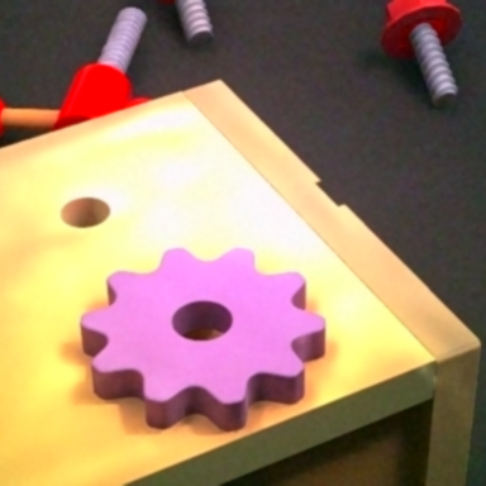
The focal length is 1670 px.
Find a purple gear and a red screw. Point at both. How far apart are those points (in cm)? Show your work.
Purple gear: pixel (137, 356), depth ≈ 35.9 cm
Red screw: pixel (417, 38), depth ≈ 68.0 cm
Difference across the image ≈ 14.8 cm
Depth difference = 68.0 - 35.9 = 32.1 cm
Straight-line distance = sqrt(difference across the image^2 + depth difference^2) = sqrt(14.8^2 + 32.1^2) = 35.3 cm
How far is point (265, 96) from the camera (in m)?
0.684
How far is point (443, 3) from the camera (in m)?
0.674
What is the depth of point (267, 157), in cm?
43.0
